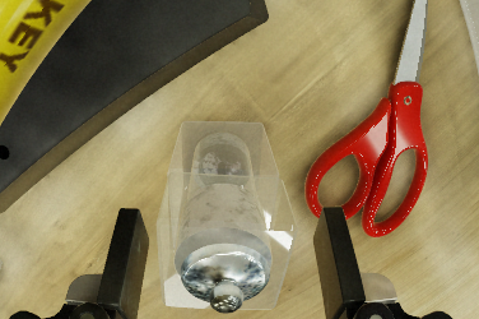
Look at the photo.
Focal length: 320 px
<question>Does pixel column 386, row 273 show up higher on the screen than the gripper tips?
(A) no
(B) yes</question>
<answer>(A) no</answer>
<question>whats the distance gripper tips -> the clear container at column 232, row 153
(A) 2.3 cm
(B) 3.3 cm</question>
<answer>(A) 2.3 cm</answer>
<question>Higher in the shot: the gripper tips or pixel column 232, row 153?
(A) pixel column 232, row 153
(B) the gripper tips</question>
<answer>(A) pixel column 232, row 153</answer>
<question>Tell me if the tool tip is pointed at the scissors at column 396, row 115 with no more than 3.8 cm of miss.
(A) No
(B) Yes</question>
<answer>(A) No</answer>
